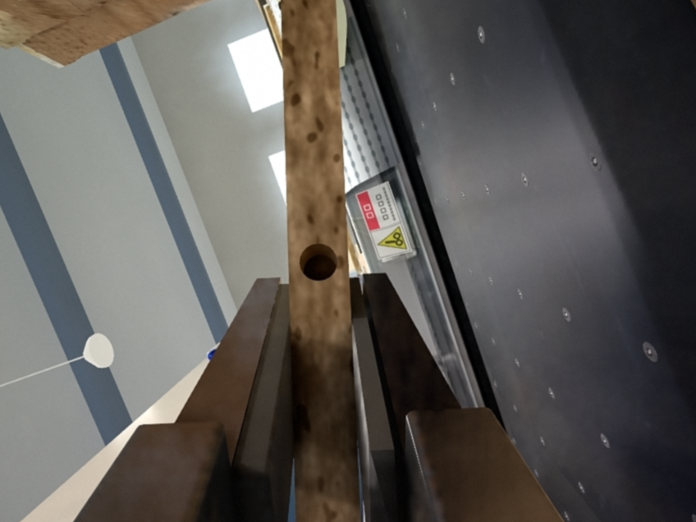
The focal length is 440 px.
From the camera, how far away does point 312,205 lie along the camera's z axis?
0.062 metres

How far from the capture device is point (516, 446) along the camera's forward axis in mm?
572

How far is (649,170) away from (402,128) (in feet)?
1.494

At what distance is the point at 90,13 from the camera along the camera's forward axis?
0.501 m

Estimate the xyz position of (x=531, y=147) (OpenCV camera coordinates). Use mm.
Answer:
(95, -59, 233)

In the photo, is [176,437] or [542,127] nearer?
[176,437]

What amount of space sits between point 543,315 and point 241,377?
29.2cm

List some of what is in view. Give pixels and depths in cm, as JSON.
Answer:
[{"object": "wood board", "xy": [304, 13], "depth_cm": 6.7}]

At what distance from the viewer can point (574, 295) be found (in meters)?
0.241

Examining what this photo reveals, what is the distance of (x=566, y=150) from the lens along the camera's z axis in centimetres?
19.9

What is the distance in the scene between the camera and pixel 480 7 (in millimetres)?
238

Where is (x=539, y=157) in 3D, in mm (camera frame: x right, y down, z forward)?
(97, -52, 227)

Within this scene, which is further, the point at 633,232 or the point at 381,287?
the point at 633,232

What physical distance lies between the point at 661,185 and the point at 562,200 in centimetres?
7.2

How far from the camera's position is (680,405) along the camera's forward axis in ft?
0.578

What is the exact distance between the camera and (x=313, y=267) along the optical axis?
0.223 ft

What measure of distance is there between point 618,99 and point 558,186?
6.7cm

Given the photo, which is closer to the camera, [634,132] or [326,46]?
[326,46]
